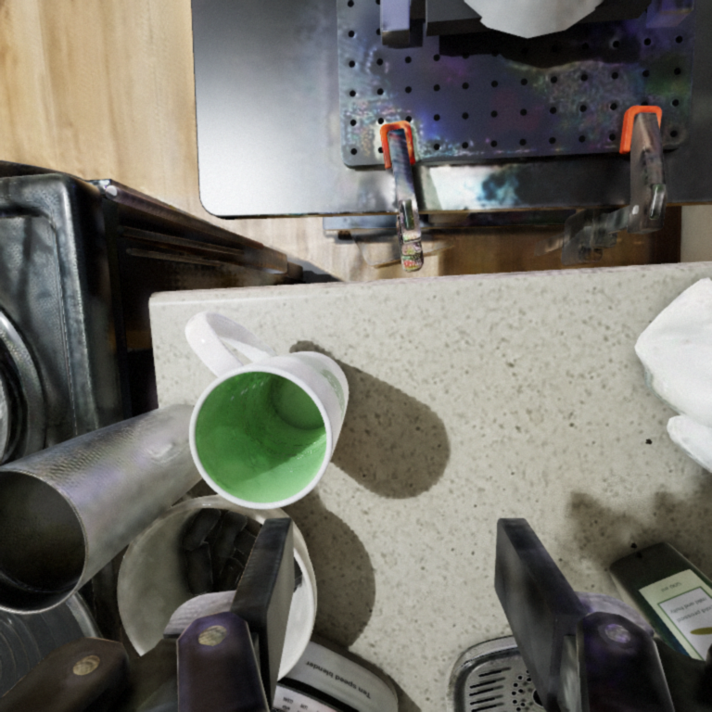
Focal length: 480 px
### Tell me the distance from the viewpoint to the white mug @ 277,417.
41.6cm

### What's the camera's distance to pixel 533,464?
41.2cm

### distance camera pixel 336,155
46.0cm

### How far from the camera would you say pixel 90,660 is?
7.6cm

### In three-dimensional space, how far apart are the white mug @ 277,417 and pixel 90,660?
34.1cm

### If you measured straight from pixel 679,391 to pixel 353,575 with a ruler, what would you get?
31.0cm

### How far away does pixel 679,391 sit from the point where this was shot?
35.7cm

